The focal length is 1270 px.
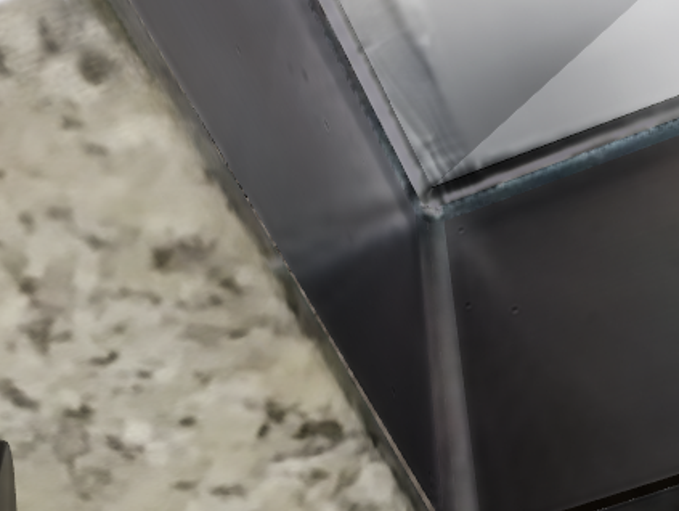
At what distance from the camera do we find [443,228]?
40.0 cm

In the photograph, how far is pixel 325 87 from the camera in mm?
344

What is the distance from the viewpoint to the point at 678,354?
0.320 m

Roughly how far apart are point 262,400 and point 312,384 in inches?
0.42

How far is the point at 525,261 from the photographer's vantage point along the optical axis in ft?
1.220

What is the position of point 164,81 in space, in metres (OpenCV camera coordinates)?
(-0.030, -0.030, 0.222)

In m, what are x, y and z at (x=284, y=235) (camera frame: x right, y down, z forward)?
(-0.011, -0.004, 0.263)

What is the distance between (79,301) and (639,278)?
0.169 meters

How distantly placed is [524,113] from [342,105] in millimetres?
69

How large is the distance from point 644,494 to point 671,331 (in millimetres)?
49

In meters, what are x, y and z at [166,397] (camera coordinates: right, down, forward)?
(-0.034, 0.028, 0.253)

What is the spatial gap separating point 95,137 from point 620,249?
0.186 metres

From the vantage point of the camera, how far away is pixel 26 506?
27.1cm

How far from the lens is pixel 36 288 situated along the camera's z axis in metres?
0.237

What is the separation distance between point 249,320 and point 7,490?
14.7cm

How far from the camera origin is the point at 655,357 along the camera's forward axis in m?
0.322

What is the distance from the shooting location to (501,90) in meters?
0.391

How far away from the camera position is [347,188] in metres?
0.328
